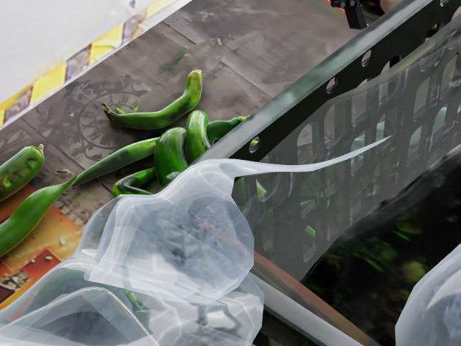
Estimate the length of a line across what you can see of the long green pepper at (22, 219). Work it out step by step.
True size ≈ 2.4 cm
Edges: (15, 210), (32, 231)
Size in pixels = √((32 − 15)² + (231 − 210)²) = 27 px
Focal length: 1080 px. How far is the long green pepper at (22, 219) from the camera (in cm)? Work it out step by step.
Depth = focal length × true size / size in pixels = 1080 × 2.4 / 27 = 96.0 cm
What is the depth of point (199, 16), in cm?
115.2
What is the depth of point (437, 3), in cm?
79.1
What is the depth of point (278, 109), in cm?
71.2
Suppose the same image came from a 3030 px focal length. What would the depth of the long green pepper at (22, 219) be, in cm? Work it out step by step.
Depth = focal length × true size / size in pixels = 3030 × 2.4 / 27 = 269.3 cm
